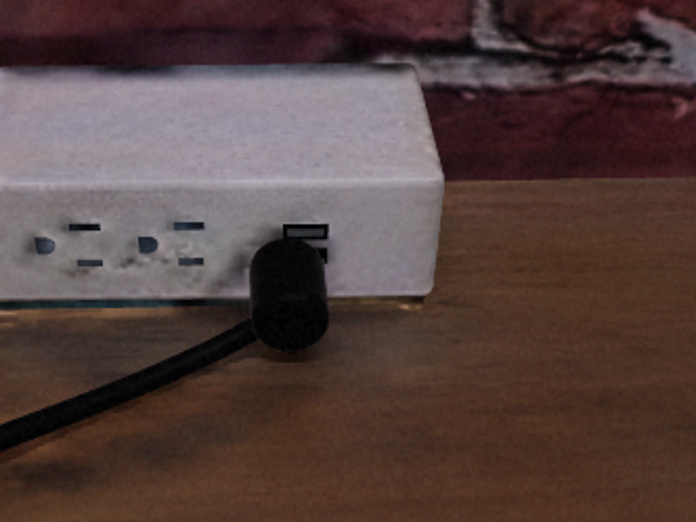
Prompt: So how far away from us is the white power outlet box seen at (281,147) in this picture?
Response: approximately 307 mm

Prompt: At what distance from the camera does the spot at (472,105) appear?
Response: approximately 388 mm

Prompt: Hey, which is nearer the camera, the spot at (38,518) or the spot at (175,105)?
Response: the spot at (38,518)

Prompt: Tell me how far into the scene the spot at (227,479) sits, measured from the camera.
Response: approximately 269 mm

